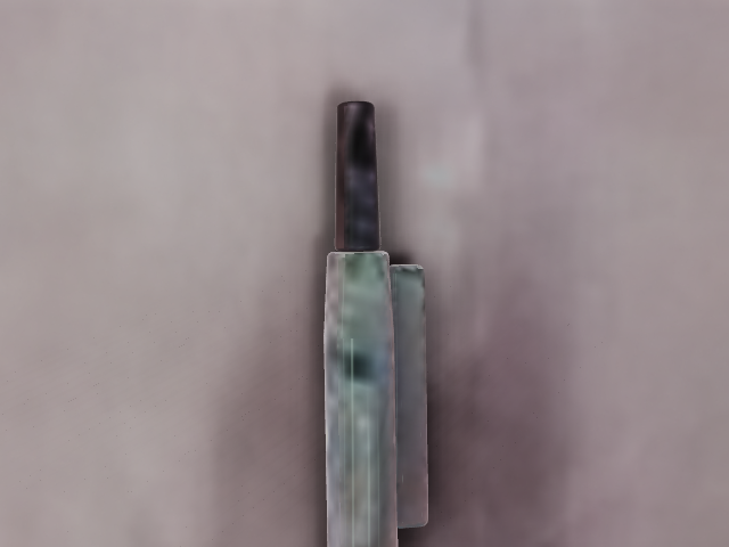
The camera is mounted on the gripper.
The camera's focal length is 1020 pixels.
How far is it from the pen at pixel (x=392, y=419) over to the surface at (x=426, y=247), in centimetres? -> That's roughly 2.6 centimetres.
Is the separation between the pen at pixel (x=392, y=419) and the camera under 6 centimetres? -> no
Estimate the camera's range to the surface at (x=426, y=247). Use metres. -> It's 0.152 metres away.
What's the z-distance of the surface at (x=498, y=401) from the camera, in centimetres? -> Depth: 15.3 centimetres.
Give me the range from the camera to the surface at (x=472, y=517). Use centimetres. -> The camera is 15.3 centimetres from the surface at (x=472, y=517).
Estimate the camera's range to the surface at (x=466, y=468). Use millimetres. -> Its depth is about 153 millimetres.
